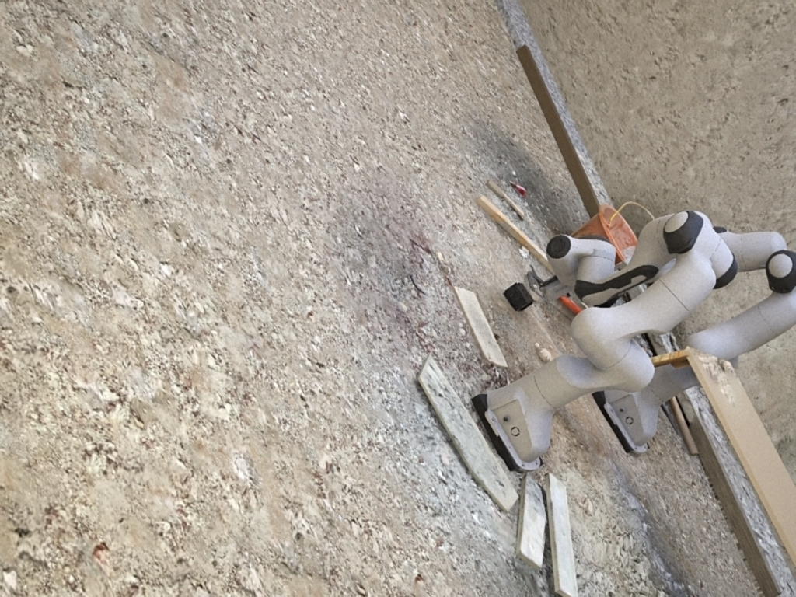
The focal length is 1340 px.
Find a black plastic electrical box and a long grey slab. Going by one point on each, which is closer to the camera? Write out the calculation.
Black plastic electrical box: pixel (515, 300), depth ~ 379.6 cm
Long grey slab: pixel (454, 425), depth ~ 308.0 cm
Compare the depths: 308.0 < 379.6
Closer to the camera: long grey slab
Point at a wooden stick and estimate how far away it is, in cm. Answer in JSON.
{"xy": [526, 242], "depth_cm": 418.1}
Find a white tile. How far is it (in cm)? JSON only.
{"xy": [486, 333], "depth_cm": 355.5}
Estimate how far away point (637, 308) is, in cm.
313.4
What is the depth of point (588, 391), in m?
3.21
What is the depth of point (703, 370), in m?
3.46
